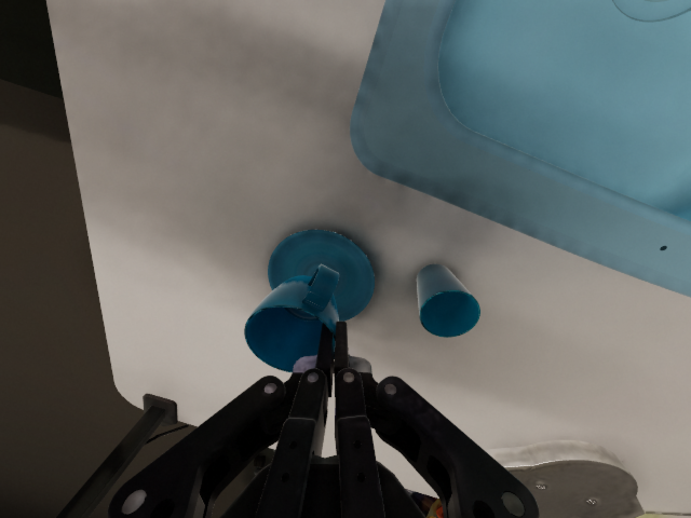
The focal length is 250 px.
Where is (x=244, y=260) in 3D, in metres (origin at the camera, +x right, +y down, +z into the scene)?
(-0.097, 0.002, 0.239)

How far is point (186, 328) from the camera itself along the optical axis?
285 millimetres

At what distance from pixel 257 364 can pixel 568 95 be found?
34.9 cm

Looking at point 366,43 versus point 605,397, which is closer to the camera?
point 366,43

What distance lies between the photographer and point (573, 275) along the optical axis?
0.209 metres

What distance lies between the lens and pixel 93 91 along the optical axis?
190mm

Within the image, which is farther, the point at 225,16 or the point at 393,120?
the point at 225,16

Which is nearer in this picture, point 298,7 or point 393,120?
point 393,120

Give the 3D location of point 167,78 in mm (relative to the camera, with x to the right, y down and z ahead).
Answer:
(-130, -132, 181)

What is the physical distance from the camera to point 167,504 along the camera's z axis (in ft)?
0.241

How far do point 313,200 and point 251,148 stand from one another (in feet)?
0.204

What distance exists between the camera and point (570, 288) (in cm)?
21.4

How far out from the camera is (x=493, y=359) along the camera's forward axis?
256 millimetres

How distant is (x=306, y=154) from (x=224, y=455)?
0.608ft

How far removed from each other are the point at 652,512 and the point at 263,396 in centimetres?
57.8

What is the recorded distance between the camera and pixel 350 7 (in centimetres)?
15.3

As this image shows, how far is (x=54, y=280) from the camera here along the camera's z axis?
1164mm

